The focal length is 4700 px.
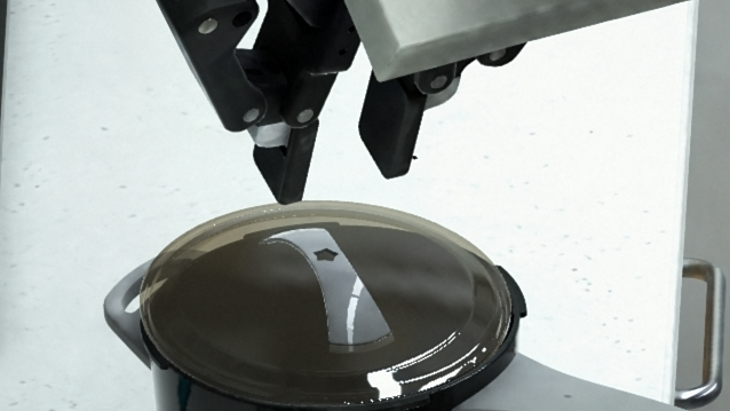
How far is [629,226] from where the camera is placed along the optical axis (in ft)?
5.395

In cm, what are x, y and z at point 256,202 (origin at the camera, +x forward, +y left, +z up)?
(166.7, 3.8, 0.1)

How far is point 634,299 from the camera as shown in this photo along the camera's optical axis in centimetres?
159.8

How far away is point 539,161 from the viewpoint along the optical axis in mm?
1689

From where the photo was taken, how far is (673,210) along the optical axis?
165.4 cm

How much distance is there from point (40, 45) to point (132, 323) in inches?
13.98

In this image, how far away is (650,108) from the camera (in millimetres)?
1724

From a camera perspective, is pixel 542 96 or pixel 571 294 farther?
pixel 542 96

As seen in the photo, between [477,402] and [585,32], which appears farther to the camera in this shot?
[585,32]

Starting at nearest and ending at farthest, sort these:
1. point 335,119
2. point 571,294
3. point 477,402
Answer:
point 477,402 < point 571,294 < point 335,119

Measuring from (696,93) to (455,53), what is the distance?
90.3 centimetres

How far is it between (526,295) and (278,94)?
29.2 cm

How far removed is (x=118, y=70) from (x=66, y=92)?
0.082 feet

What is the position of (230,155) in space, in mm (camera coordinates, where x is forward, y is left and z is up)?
(1699, 49, 18)

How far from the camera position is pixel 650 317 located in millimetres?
1587

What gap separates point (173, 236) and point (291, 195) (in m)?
0.287

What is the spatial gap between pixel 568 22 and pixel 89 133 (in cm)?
53.4

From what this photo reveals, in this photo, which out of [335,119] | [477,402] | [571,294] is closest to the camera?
[477,402]

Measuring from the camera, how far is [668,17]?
70.48 inches

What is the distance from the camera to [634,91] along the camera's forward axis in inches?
68.37

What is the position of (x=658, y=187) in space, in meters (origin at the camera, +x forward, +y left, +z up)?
(1.669, -0.104, 0.007)

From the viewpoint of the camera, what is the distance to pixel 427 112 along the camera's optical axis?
1725 millimetres

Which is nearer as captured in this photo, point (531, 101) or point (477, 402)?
point (477, 402)
